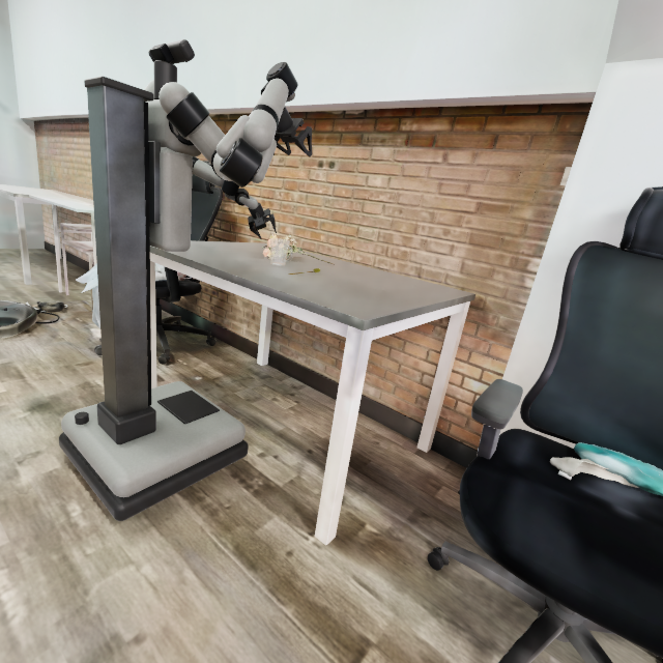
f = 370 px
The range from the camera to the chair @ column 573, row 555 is 70.2 cm.
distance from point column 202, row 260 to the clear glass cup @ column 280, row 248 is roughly 29.1 cm
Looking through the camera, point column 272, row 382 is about 215.7 cm away.
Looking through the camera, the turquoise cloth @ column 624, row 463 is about 91.9 cm away.
